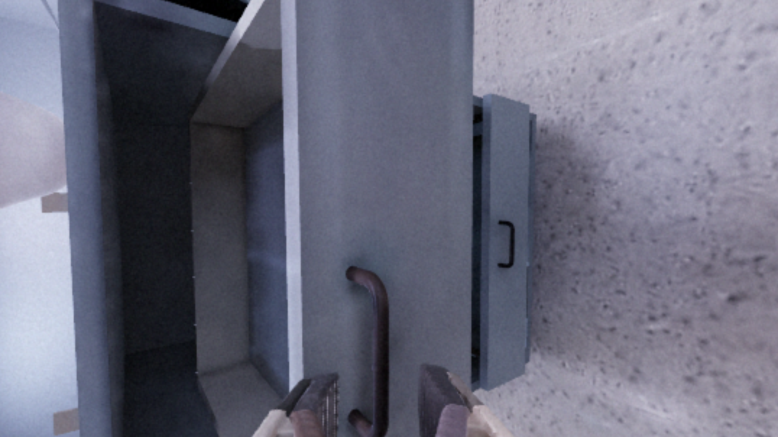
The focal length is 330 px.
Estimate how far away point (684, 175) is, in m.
0.60
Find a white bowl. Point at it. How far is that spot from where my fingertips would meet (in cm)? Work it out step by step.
Where the fingertips would meet: pixel (378, 385), depth ≈ 16.2 cm
White bowl: pixel (10, 148), depth ≈ 30.1 cm
Forward = object depth - fingertip depth = 30.1 - 16.2 = 13.9 cm
Right of the fingertips ≈ -33.0 cm
Down from the fingertips ≈ -14.6 cm
Total distance = sqrt(forward^2 + right^2 + down^2) = sqrt(13.9^2 + (-33.0)^2 + (-14.6)^2) = 38.7 cm
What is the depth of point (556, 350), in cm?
80.1
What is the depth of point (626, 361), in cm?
68.6
